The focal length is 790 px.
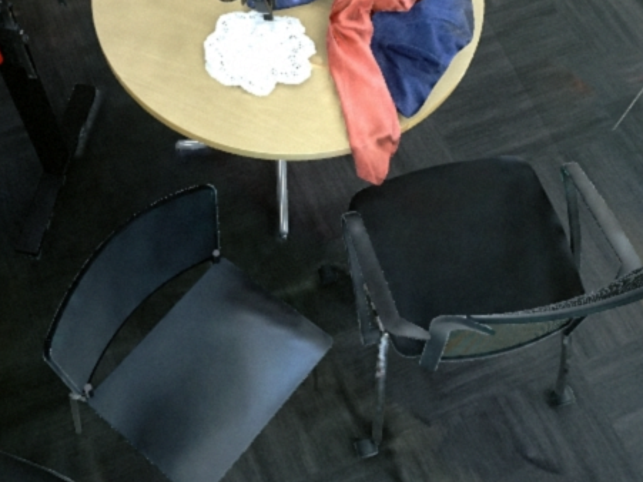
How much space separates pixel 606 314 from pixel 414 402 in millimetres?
630

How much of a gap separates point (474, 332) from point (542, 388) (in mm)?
688

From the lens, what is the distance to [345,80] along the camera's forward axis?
172.1cm

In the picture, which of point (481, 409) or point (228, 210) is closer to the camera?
point (481, 409)

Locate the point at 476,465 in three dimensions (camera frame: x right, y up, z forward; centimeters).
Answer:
(40.7, -59.2, 212.4)

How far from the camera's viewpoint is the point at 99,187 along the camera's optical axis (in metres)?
2.398

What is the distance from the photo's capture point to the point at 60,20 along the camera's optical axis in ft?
8.749

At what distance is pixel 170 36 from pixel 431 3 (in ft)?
1.920

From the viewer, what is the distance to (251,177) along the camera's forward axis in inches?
96.60

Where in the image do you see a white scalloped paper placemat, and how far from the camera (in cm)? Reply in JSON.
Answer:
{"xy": [265, 50], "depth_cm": 174.8}

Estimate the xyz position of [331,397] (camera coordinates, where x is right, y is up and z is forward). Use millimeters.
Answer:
(26, -426, 2172)

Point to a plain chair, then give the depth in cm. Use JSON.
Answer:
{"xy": [218, 331], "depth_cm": 174.1}

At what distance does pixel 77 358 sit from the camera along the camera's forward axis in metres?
1.568

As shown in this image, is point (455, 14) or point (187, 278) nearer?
point (455, 14)

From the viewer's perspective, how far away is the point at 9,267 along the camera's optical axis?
2261mm

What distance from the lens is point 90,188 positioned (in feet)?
7.853

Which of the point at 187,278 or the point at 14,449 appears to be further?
the point at 187,278

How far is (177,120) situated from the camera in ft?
5.509

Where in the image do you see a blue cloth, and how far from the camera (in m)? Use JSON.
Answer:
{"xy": [397, 42], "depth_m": 1.761}

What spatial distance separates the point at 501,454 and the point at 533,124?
3.519 feet
